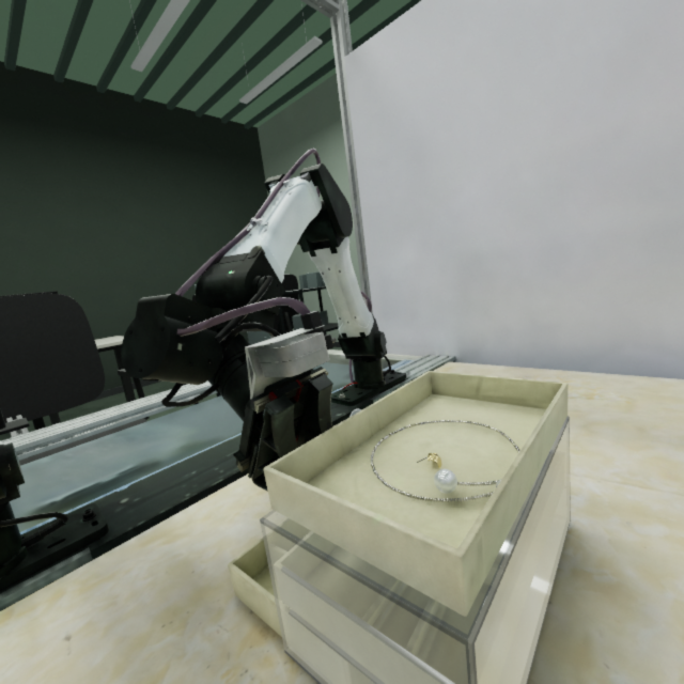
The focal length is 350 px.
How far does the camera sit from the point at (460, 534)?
18.3 centimetres

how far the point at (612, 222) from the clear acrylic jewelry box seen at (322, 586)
81.0 centimetres

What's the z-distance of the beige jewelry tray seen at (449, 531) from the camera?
18.6 centimetres

